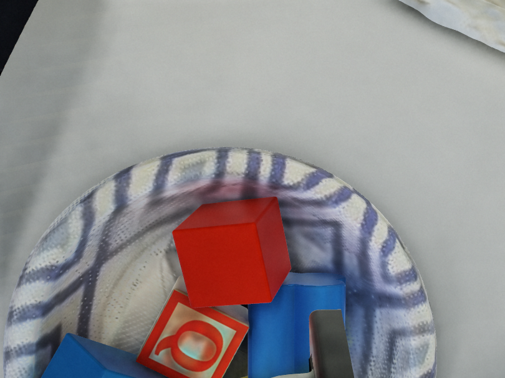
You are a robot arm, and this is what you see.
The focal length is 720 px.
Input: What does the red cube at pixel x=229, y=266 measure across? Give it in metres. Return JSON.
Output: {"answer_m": 0.040}
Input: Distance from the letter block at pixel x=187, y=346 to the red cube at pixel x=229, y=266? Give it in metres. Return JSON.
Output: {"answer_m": 0.037}
